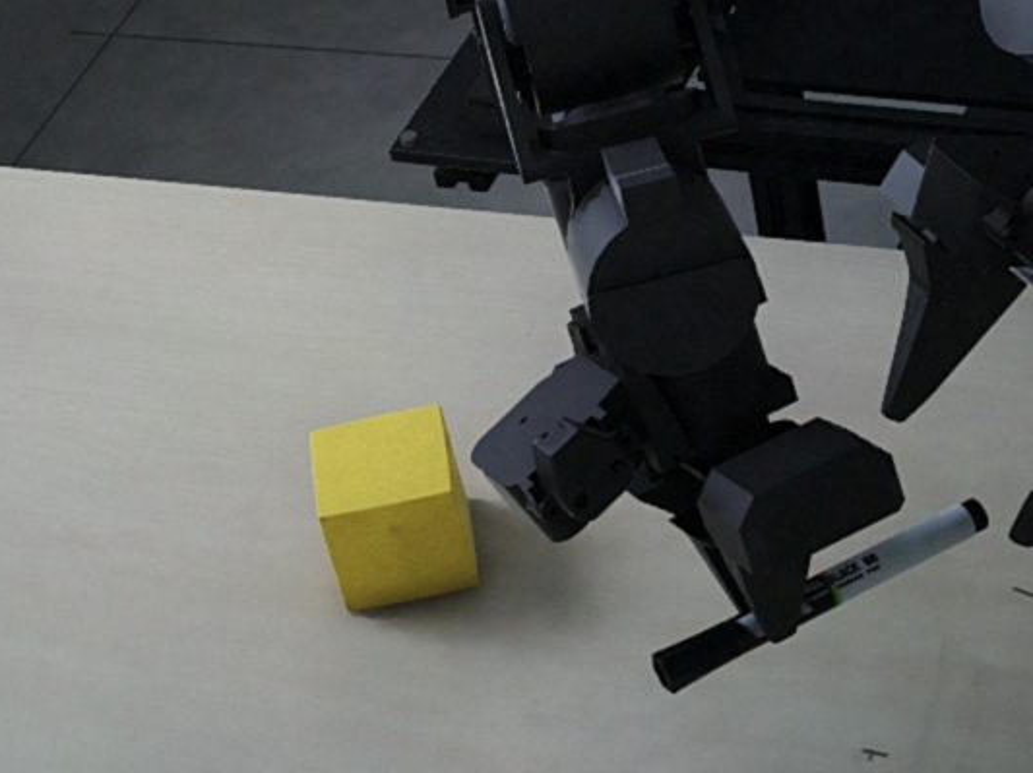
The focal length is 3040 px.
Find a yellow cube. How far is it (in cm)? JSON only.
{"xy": [384, 516], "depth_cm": 131.9}
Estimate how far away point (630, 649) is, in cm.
130.2
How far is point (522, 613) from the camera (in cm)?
133.3
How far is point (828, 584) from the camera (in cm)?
115.7
